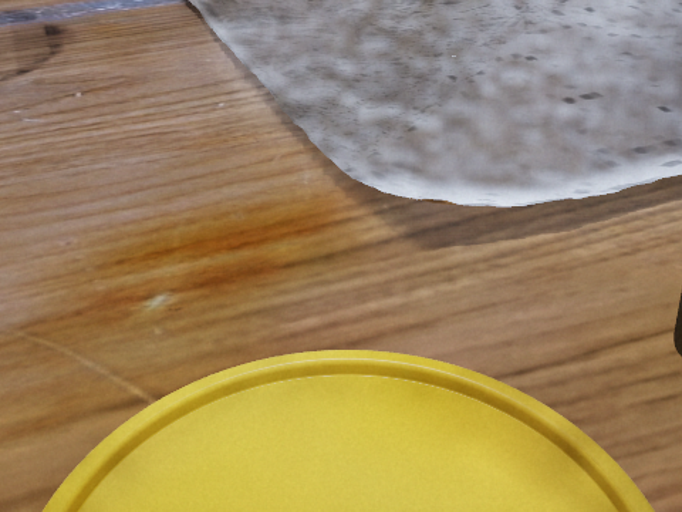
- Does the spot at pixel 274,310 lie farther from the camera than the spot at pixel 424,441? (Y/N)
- Y
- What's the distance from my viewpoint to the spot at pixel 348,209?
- 23.5 centimeters
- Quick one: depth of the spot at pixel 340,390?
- 11.4 centimeters
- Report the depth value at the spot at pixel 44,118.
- 28.6 centimeters
